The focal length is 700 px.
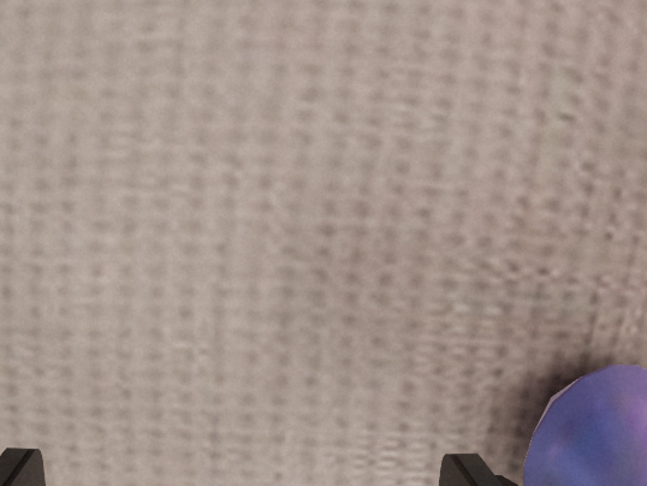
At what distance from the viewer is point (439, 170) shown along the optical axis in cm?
24.0

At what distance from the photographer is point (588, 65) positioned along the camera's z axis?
0.775 ft

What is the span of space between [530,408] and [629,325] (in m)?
0.050

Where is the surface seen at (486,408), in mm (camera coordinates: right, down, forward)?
(62, 61, 255)

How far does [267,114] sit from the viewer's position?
9.26 inches

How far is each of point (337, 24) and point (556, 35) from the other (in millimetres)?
77

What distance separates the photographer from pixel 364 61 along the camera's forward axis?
23.4cm

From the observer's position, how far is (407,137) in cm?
23.8

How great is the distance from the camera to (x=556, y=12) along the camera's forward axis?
233 millimetres

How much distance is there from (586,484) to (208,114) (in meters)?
0.184

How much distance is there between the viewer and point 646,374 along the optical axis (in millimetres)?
237

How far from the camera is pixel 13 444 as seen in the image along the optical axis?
0.820ft

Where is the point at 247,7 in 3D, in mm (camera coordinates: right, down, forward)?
(-24, -80, 229)

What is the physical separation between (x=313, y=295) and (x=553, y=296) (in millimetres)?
88

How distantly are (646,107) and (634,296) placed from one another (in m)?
0.071

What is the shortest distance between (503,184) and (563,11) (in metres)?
0.067

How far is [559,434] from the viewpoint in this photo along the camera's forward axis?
0.229 metres

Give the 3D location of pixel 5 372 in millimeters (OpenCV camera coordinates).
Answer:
(-121, 47, 245)
